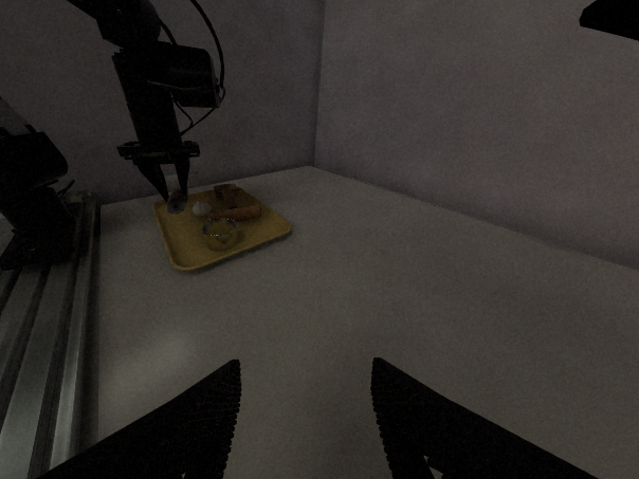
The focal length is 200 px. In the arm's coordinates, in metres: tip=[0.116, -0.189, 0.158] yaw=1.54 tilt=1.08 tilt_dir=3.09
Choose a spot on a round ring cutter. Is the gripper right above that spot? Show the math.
Round ring cutter: at (225, 226)
Where the gripper would land: (297, 459)
Error right in the image ≈ -0.143 m
Error up in the image ≈ 0.292 m
Image right, in the arm's axes = (cos(yaw), sin(yaw)) = (cos(1.54), sin(1.54)) = (0.031, 1.000)
Image up, in the arm's axes = (-sin(yaw), cos(yaw)) = (-1.000, 0.031)
Move = error right · image right + error up · image up = -0.143 · (0.031, 1.000) + 0.292 · (-1.000, 0.031) = (-0.296, -0.134) m
Target = tip + move = (0.116, -0.189) + (-0.296, -0.134) = (-0.180, -0.323) m
Distance to move = √((-0.296)² + (-0.134)²) = 0.325 m
Lined up (within 0.02 m)? 0.325 ≥ 0.02, so no
